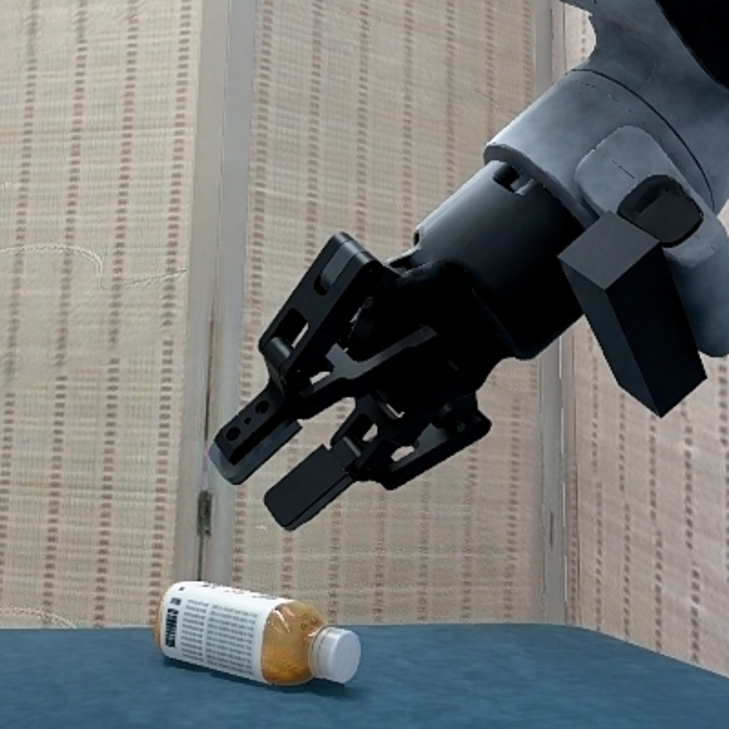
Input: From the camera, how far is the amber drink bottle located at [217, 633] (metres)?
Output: 0.754 m
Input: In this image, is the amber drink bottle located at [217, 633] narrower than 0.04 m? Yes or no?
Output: No
